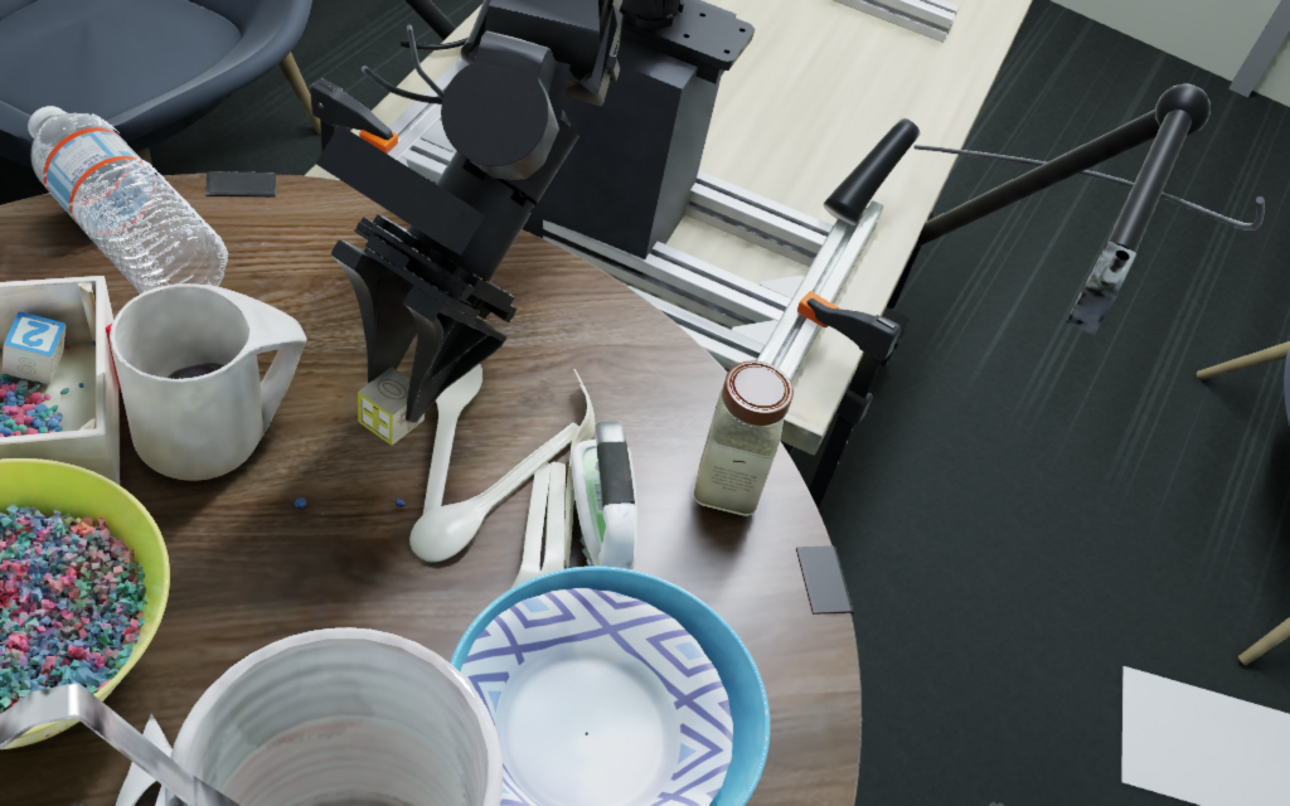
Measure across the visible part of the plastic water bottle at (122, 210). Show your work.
Actual span ≈ 6.6 cm
Opposite edges: (91, 239), (160, 175)
Apparent span = √((160 - 91)² + (239 - 175)²) = 94 px
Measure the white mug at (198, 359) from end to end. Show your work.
Actual span ≈ 12.1 cm
Opposite edges: (155, 469), (226, 289)
Apparent span = √((226 - 155)² + (469 - 289)²) = 193 px
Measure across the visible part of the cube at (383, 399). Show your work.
Actual span ≈ 4.0 cm
Opposite edges: (370, 382), (409, 431)
Apparent span = √((409 - 370)² + (431 - 382)²) = 63 px
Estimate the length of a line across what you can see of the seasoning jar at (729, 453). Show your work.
Actual span ≈ 4.5 cm
Opposite edges: (704, 446), (772, 465)
Apparent span = √((772 - 704)² + (465 - 446)²) = 71 px
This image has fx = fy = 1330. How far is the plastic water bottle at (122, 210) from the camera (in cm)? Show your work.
Depth = focal length · actual span / apparent span = 1330 · 6.6 / 94 = 93.4 cm
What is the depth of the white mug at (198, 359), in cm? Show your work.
Depth = focal length · actual span / apparent span = 1330 · 12.1 / 193 = 83.4 cm
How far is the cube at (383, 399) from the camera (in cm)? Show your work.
Depth = focal length · actual span / apparent span = 1330 · 4.0 / 63 = 84.4 cm
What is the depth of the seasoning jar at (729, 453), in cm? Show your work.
Depth = focal length · actual span / apparent span = 1330 · 4.5 / 71 = 84.3 cm
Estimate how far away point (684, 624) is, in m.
0.766
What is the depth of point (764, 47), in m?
1.673
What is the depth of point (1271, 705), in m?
2.099
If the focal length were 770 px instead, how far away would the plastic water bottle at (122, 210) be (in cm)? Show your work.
Depth = focal length · actual span / apparent span = 770 · 6.6 / 94 = 54.1 cm
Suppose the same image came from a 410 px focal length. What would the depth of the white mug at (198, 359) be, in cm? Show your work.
Depth = focal length · actual span / apparent span = 410 · 12.1 / 193 = 25.7 cm
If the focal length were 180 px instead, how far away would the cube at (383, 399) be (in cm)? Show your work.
Depth = focal length · actual span / apparent span = 180 · 4.0 / 63 = 11.4 cm
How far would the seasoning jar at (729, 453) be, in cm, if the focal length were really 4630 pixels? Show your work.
Depth = focal length · actual span / apparent span = 4630 · 4.5 / 71 = 293.5 cm
